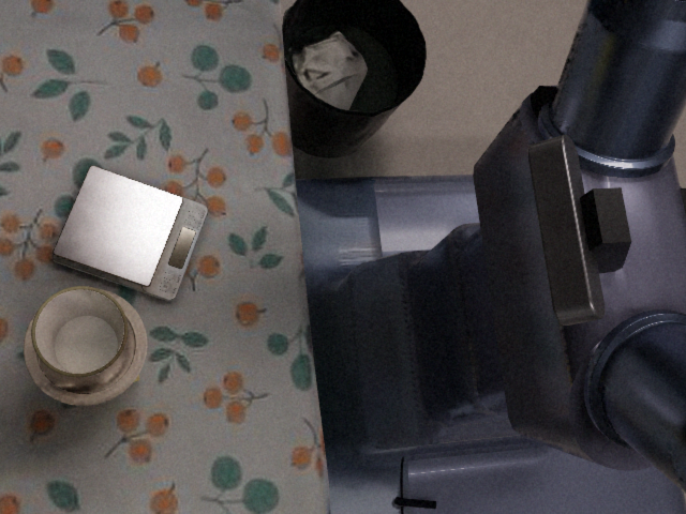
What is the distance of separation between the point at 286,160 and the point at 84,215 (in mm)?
216

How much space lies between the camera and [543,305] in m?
0.67

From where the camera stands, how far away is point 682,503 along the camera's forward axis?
1.29 m

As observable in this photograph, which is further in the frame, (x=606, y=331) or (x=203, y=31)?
(x=203, y=31)

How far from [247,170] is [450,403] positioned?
336 millimetres

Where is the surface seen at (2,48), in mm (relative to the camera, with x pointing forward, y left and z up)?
(901, 348, 213)

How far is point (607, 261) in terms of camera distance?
0.60 meters

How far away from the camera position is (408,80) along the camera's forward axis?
5.257ft

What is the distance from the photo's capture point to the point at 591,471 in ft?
4.15

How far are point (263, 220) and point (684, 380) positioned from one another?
0.48 meters

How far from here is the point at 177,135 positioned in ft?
3.00

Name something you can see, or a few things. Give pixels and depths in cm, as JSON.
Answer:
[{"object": "white paper cup", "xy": [97, 328], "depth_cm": 77.2}, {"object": "kitchen scale", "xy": [155, 245], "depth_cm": 86.3}]

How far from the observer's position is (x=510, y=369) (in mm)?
730

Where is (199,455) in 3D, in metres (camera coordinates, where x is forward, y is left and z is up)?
(0.836, 0.136, -0.189)

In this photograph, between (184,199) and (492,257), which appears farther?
(184,199)

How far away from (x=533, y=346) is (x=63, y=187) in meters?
0.49

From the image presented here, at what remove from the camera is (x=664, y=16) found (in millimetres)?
575
